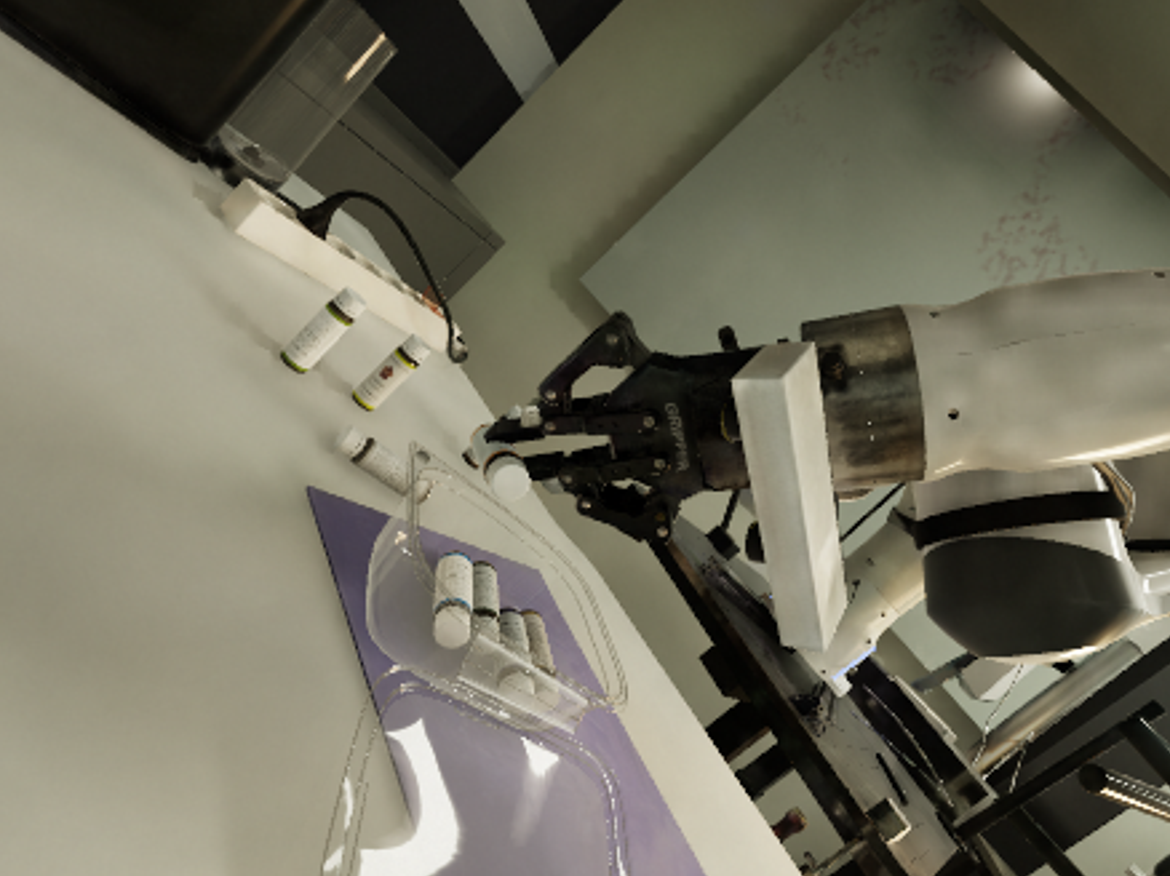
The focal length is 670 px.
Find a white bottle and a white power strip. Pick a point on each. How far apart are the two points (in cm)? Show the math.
White bottle: pixel (321, 332), depth ≈ 52.0 cm
White power strip: pixel (305, 249), depth ≈ 69.3 cm
Offset in the image plane ≈ 15.3 cm
Depth offset = 69.3 - 52.0 = 17.3 cm
Total distance = √(offset in the image plane² + depth offset²) = √(15.3² + 17.3²) = 23.1 cm
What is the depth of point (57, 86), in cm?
56.0
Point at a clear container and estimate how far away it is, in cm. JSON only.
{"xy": [458, 839], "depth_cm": 28.5}
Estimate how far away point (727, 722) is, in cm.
127.7
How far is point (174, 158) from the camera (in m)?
0.66
